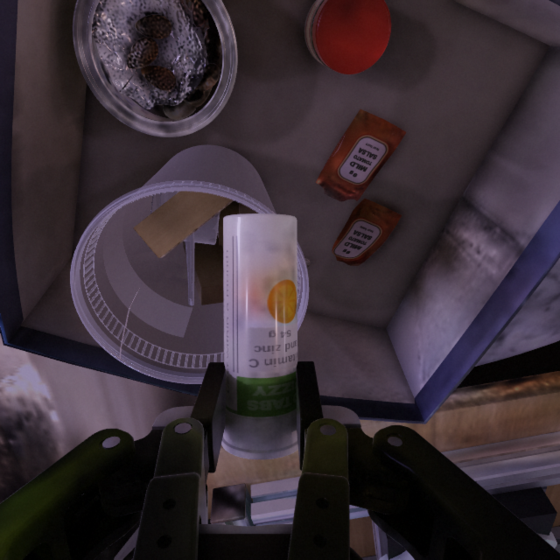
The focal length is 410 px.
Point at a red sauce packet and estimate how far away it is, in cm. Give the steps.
Position in the image: (358, 173)
Edge pixels: (333, 197), (384, 119)
Span in pixels = √((384 − 333)² + (197 − 119)²) = 93 px
Real span ≈ 6.9 cm
Depth = focal length × real span ÷ span in pixels = 410 × 6.9 ÷ 93 = 30.4 cm
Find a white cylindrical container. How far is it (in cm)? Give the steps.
Position in the image: (272, 308)
Edge pixels: (260, 213), (260, 417)
Span in pixels = 417 − 213 = 204 px
Real span ≈ 7.3 cm
Depth = focal length × real span ÷ span in pixels = 410 × 7.3 ÷ 204 = 14.7 cm
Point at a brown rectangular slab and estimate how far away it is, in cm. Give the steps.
Position in the image: (162, 225)
Edge pixels: (170, 198), (196, 230)
Span in pixels = √((196 − 170)² + (230 − 198)²) = 41 px
Real span ≈ 2.6 cm
Depth = focal length × real span ÷ span in pixels = 410 × 2.6 ÷ 41 = 26.0 cm
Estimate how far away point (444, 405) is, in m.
0.430
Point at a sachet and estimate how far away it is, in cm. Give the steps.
Position in the image: (347, 248)
Edge pixels: (347, 265), (381, 205)
Span in pixels = √((381 − 347)² + (265 − 205)²) = 69 px
Real span ≈ 6.2 cm
Depth = focal length × real span ÷ span in pixels = 410 × 6.2 ÷ 69 = 36.8 cm
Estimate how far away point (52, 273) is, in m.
0.315
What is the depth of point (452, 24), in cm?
28.0
